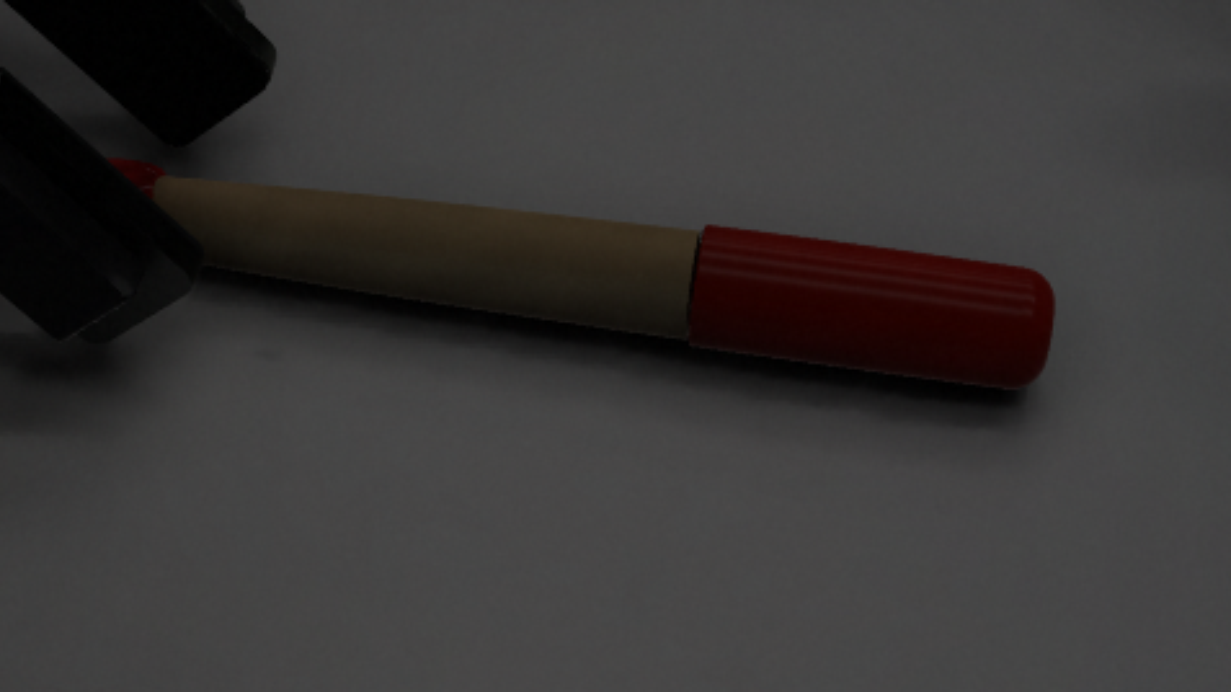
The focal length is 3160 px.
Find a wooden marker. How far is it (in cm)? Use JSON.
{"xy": [298, 233], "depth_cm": 42.2}
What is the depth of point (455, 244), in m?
0.42
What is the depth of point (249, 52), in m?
0.43
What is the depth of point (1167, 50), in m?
0.48
